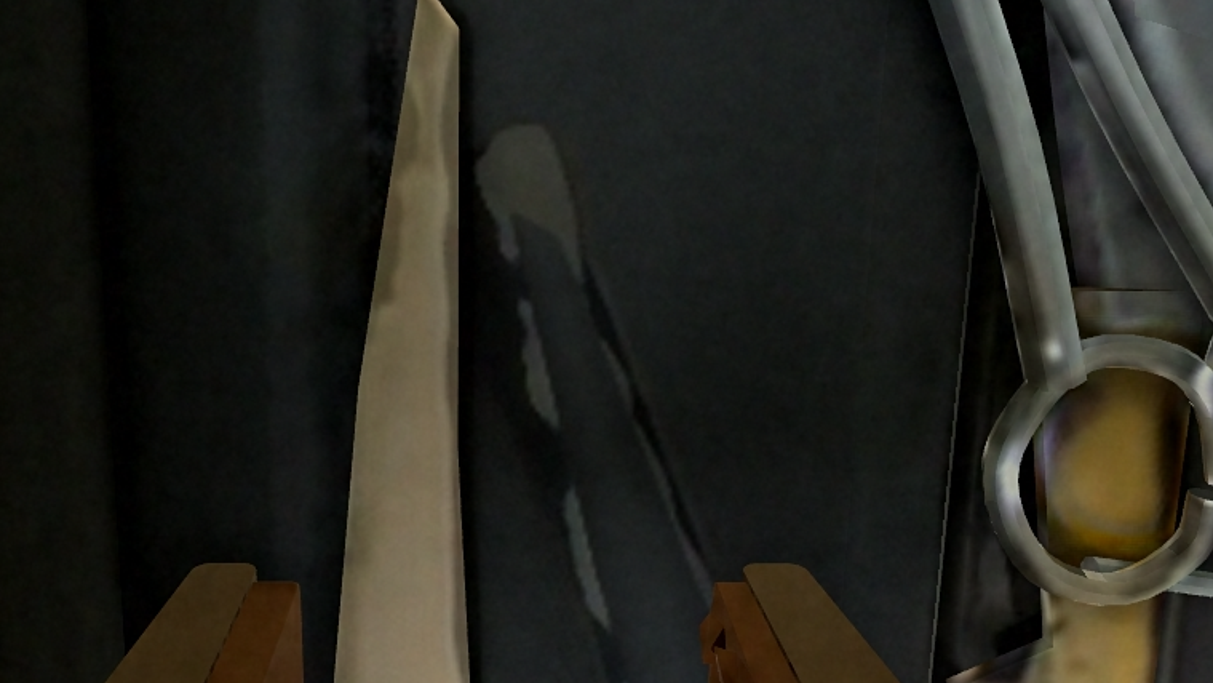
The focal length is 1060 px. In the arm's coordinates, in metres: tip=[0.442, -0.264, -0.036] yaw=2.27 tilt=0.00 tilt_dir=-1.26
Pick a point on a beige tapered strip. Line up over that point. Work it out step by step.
Beige tapered strip: at (403, 664)
Where the gripper would land: (496, 489)
Offset right in the image ~ -0.009 m
Offset up in the image ~ -0.017 m
Image right, in the arm's axes = (cos(yaw), sin(yaw)) = (cos(2.27), sin(2.27)) = (-0.644, 0.765)
Image up, in the arm's axes = (-sin(yaw), cos(yaw)) = (-0.765, -0.644)
Move = offset right * image right + offset up * image up = -0.009 * (-0.644, 0.765) + (-0.017) * (-0.765, -0.644) = (0.019, 0.004) m
Goal = tip + move = (0.442, -0.264) + (0.019, 0.004) = (0.461, -0.260) m
Length of the move = sqrt(0.019**2 + 0.004**2) = 0.019 m
Lined up before moving (within 0.02 m)? 0.019 < 0.02, so yes
